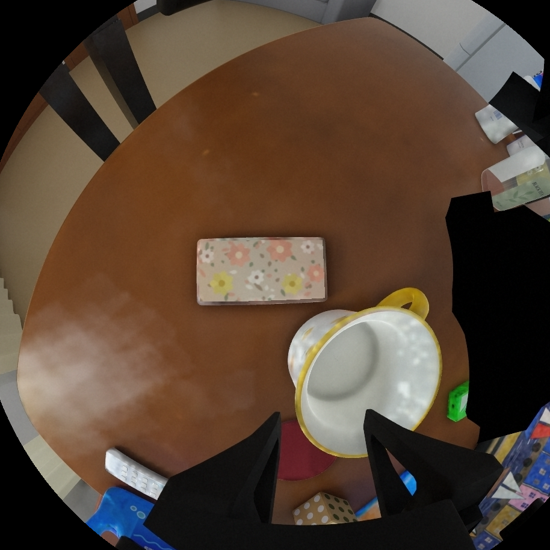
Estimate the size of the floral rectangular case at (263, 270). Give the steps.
Actual size ≈ 10.5 cm
Opposite edges: (196, 272), (326, 269)
Apparent size = sqrt((326 - 196)^2 + (272 - 269)^2) = 130 px
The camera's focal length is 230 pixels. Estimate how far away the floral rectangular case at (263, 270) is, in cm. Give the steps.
Distance = focal length * actual size / apparent size = 230 * 10.5 / 130 = 18.6 cm
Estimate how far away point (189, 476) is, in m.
0.037
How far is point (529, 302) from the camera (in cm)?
1.2
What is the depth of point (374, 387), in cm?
18.2
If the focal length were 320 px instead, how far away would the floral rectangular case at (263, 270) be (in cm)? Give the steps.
Distance = focal length * actual size / apparent size = 320 * 10.5 / 130 = 25.8 cm
